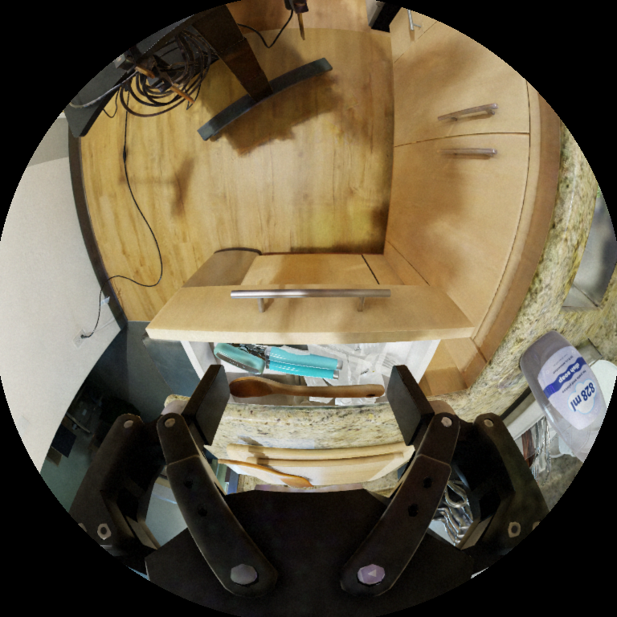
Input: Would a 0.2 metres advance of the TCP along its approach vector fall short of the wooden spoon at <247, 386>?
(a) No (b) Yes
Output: (b) Yes
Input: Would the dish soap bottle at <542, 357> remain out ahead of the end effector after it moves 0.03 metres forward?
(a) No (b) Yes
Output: (b) Yes
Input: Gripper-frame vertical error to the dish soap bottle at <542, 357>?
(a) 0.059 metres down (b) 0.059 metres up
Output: (a) 0.059 metres down
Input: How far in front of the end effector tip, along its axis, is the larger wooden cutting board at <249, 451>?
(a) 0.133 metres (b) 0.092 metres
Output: (a) 0.133 metres
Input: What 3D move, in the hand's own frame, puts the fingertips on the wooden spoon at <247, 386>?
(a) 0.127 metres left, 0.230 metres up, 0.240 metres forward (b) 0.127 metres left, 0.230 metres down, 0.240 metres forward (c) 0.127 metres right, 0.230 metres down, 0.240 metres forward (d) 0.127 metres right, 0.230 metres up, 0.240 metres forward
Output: (b) 0.127 metres left, 0.230 metres down, 0.240 metres forward
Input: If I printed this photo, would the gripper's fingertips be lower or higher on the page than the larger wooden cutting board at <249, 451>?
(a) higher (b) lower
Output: (a) higher
